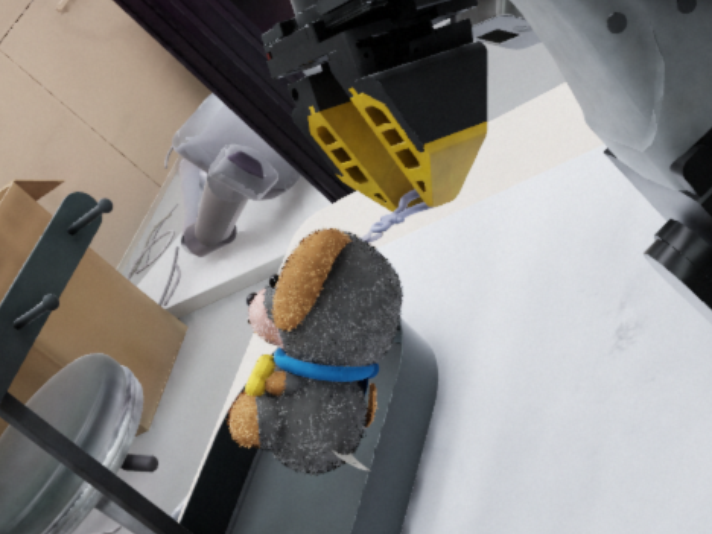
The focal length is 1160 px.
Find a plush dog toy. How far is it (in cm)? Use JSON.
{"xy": [340, 312], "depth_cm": 47.4}
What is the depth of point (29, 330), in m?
0.596
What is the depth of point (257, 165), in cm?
239.1
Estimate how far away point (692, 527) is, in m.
0.448
